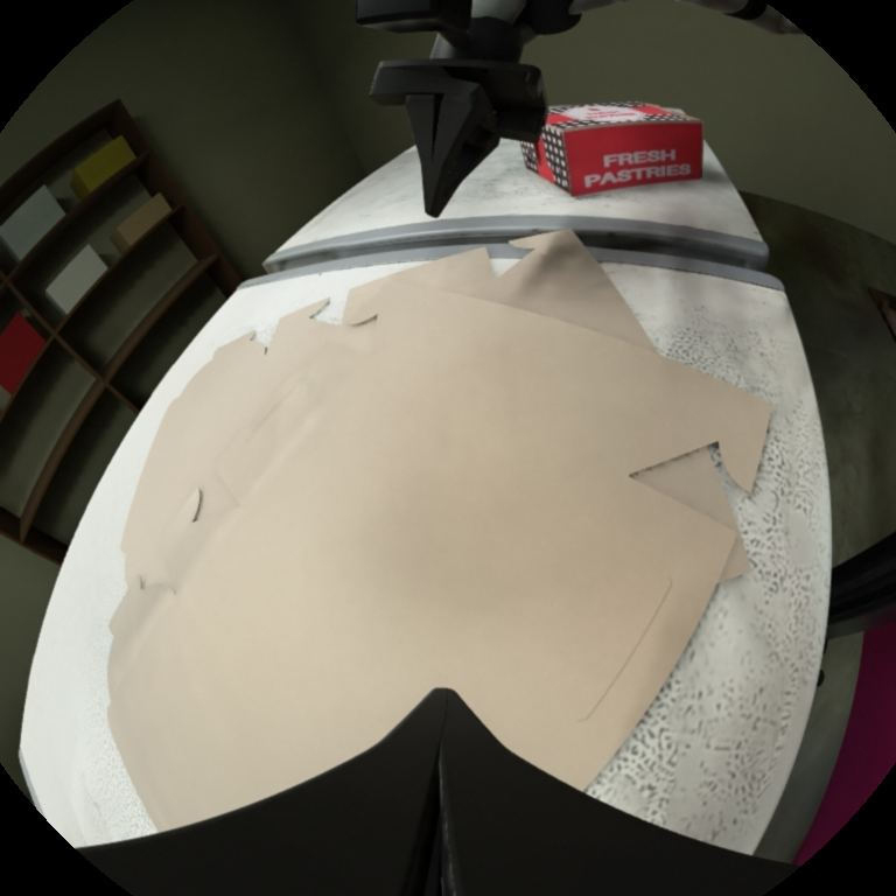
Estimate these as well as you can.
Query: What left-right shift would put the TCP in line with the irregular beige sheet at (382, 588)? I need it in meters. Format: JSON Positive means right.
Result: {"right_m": -0.029}
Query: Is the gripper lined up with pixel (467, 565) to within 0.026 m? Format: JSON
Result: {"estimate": true}
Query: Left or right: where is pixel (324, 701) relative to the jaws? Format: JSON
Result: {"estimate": "left"}
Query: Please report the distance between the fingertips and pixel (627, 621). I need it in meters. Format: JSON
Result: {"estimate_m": 0.094}
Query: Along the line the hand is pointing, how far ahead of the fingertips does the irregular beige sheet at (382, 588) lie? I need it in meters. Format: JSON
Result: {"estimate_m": 0.098}
